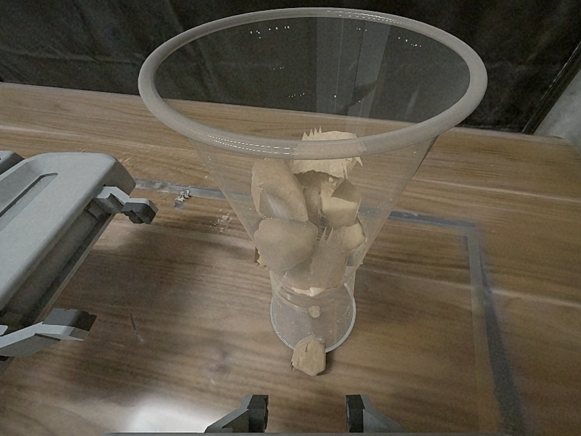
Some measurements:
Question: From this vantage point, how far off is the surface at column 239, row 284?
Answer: about 29.1 cm

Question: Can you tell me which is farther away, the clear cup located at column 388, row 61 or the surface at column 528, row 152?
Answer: the surface at column 528, row 152

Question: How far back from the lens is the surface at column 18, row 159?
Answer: about 23.6 cm

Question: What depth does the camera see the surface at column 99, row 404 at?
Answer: about 23.5 cm

